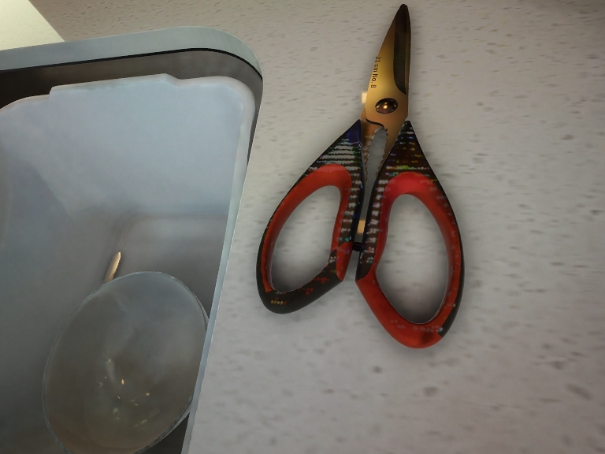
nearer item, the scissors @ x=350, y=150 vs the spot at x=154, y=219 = scissors @ x=350, y=150
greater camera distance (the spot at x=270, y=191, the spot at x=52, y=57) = spot at x=52, y=57
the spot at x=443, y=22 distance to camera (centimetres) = 21.5
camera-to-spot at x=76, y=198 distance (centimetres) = 41.1
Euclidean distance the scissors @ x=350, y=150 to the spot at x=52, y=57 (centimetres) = 33.5
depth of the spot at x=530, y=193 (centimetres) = 15.2
